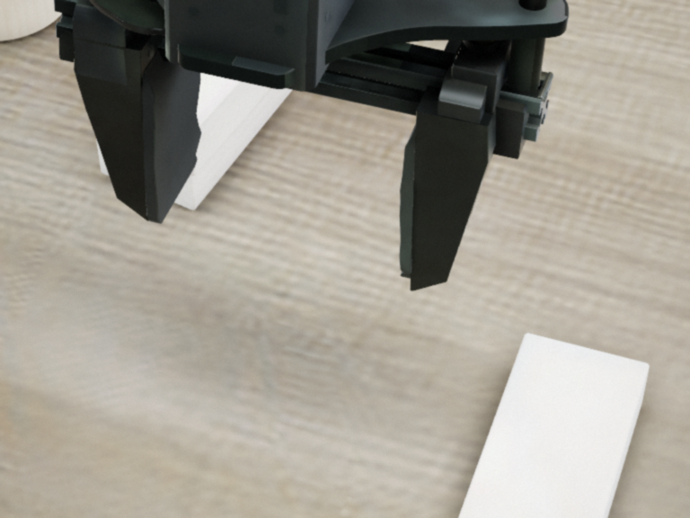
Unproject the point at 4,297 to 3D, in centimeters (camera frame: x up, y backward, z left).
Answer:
(-0.9, -45.9, 8.4)

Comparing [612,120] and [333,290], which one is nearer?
[333,290]

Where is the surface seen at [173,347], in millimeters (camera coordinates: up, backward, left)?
(-21, -448, 41)

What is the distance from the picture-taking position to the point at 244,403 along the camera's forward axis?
43.7 cm

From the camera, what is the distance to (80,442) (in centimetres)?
42.9

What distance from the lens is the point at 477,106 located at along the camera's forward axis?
350 millimetres

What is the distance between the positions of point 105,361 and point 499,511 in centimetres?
10.5

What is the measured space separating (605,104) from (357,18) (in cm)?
17.4

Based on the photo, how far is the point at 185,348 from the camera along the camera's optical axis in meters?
0.448

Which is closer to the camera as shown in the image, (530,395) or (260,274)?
(530,395)

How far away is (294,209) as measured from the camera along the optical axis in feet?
1.567

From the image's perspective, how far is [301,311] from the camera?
45.5cm

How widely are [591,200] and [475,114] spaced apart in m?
0.134

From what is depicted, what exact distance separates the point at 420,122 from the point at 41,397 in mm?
132

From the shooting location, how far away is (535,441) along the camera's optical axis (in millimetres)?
410

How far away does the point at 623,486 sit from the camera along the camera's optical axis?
0.421 m

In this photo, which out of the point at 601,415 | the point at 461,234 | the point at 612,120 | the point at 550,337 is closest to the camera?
the point at 461,234
